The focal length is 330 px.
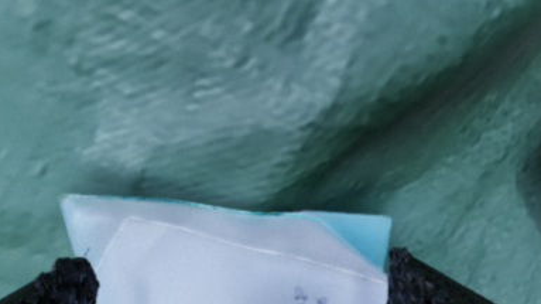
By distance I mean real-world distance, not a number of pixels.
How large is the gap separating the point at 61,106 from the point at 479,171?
0.182m

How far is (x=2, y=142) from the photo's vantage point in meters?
0.130

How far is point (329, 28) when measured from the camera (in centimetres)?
10.4

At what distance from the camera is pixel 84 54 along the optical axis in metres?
0.123

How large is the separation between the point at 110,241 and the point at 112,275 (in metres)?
0.016

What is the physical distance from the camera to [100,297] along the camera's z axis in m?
0.138

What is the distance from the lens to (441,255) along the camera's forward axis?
15.6 cm

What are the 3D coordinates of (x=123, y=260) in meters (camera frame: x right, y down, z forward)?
(-0.061, 0.045, 0.132)

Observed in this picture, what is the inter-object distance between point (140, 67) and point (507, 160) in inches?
6.40

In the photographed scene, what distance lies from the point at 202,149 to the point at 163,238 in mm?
40

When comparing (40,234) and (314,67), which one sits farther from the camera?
(40,234)

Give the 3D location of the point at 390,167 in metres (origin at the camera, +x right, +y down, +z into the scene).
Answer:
(0.051, 0.007, 0.142)

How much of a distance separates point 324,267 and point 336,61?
81 mm

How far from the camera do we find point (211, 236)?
0.419 feet

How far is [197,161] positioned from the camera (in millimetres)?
124

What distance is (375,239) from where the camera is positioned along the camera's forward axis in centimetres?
13.3

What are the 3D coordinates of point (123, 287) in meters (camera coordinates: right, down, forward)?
(-0.063, 0.058, 0.135)

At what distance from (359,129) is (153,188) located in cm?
8.6

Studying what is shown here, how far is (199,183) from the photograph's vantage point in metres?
0.128
